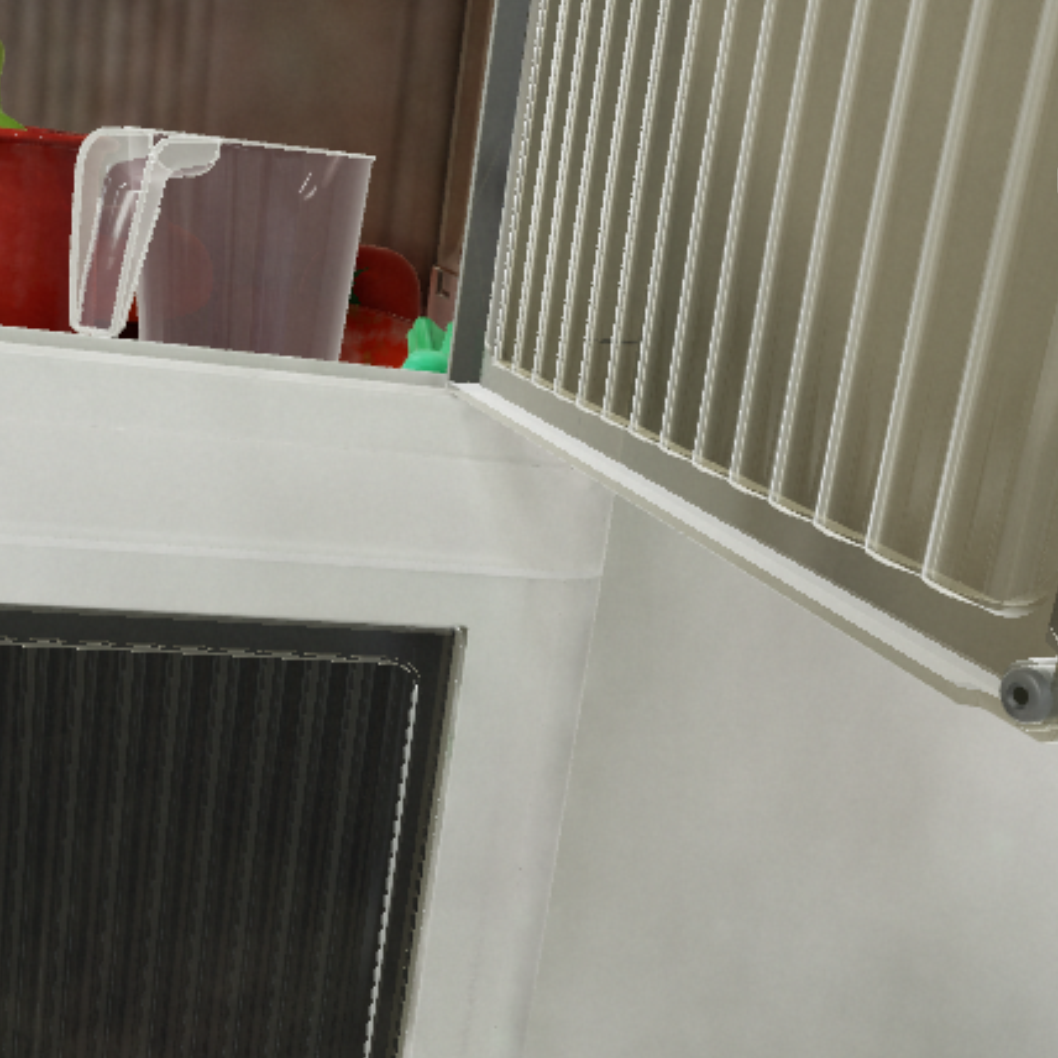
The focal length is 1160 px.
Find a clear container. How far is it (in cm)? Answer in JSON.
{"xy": [295, 221], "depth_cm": 36.9}
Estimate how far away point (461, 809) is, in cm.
32.0
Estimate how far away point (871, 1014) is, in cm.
64.6
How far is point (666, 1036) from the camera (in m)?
0.665
